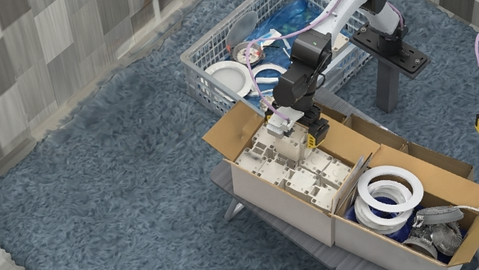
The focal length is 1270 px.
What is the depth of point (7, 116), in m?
3.450
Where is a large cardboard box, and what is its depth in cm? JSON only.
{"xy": [235, 125], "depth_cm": 303.3}
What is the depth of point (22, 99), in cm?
346.5
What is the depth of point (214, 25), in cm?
376.3
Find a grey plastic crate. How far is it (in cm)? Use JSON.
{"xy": [239, 16], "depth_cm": 362.2}
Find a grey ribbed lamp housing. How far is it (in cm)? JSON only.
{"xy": [436, 217], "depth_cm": 280.4}
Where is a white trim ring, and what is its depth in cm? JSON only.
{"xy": [414, 201], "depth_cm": 285.3}
